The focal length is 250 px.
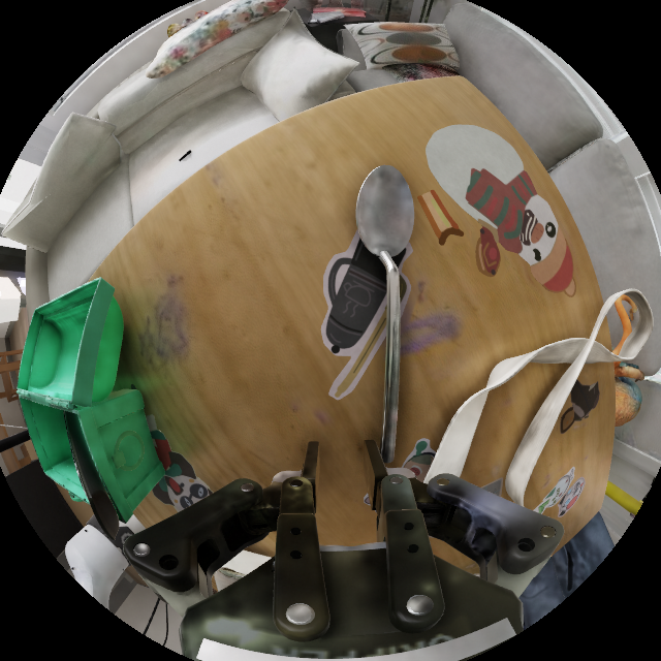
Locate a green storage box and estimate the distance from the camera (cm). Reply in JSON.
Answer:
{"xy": [65, 363], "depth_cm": 12.5}

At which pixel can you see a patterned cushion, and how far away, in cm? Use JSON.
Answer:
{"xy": [375, 59], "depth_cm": 54.7}

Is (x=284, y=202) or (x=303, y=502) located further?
(x=284, y=202)

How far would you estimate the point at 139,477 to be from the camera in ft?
0.358

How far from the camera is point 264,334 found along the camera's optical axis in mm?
130

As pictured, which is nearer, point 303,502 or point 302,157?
point 303,502

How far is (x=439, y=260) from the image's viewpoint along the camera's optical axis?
0.125 meters

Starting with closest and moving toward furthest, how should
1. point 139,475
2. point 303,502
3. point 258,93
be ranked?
point 303,502 → point 139,475 → point 258,93

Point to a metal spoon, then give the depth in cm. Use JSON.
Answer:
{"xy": [389, 232], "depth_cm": 12.3}

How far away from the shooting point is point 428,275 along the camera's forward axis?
0.126 meters

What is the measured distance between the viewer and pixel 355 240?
4.95 inches

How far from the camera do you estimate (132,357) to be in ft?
0.437

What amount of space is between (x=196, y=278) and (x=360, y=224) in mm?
98

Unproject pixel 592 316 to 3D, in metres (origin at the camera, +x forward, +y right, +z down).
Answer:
(0.122, 0.221, -0.012)

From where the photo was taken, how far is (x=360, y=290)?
12.7 cm

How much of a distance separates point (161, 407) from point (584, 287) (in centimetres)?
33.3

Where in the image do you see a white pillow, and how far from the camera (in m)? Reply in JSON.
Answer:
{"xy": [307, 63], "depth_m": 0.462}

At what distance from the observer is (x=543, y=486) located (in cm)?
13.2

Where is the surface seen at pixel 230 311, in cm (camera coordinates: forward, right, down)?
(13.0, -5.6, -1.1)

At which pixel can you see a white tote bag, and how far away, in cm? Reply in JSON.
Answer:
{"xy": [464, 425], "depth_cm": 12.0}

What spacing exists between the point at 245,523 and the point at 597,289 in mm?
291

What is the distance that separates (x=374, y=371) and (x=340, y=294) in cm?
4.5
